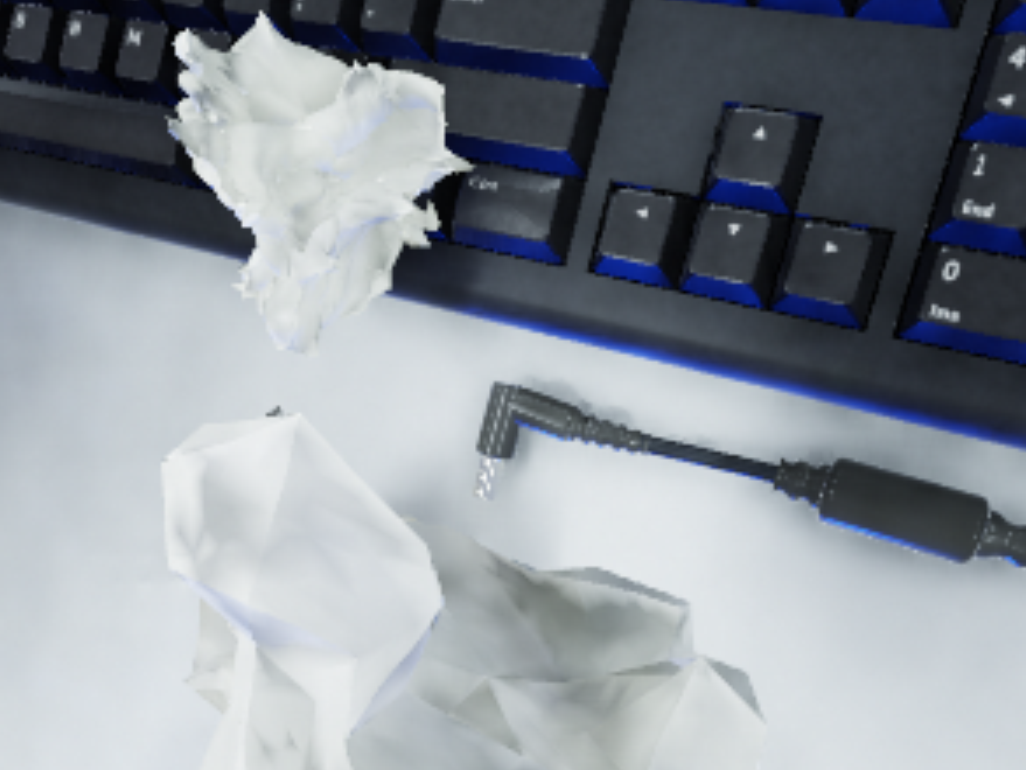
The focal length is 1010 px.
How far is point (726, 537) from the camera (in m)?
0.22
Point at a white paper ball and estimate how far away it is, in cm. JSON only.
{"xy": [316, 215], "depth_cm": 19.7}
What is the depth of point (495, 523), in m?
0.24
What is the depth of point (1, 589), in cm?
28.6
